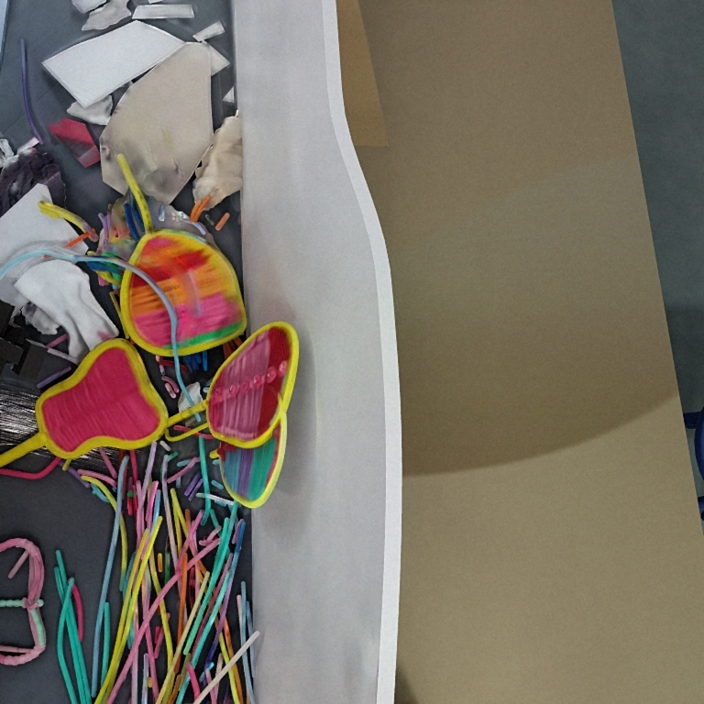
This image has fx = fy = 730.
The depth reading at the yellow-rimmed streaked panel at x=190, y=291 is 1028 mm.
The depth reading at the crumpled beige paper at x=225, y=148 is 1117 mm.
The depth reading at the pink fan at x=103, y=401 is 1000 mm.
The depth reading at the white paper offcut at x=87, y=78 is 1131 mm.
